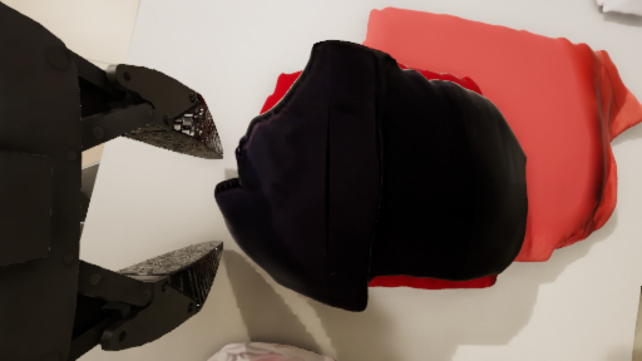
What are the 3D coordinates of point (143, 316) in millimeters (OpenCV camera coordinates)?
(-66, 51, 106)

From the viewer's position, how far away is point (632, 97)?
9.31 inches

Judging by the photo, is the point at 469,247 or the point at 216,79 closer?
the point at 469,247

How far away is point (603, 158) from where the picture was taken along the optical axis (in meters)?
0.22

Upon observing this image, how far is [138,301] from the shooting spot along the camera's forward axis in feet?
0.34

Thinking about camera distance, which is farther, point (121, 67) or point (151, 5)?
point (151, 5)

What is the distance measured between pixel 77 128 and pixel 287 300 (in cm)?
16.9

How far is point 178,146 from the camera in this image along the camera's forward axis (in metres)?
0.15

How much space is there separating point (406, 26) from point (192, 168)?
0.593 ft

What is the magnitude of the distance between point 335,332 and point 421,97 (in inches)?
6.69

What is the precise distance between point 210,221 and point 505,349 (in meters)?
0.25

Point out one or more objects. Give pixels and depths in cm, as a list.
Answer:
- black folded shirt (433,164): 14.8 cm

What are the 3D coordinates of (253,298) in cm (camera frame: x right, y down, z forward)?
(-4.7, 8.3, 19.9)

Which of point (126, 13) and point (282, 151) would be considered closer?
point (282, 151)

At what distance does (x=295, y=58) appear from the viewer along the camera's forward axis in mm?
213

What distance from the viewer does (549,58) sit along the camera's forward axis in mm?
214

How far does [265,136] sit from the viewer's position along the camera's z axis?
153 mm

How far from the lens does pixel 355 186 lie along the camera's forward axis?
13.4cm
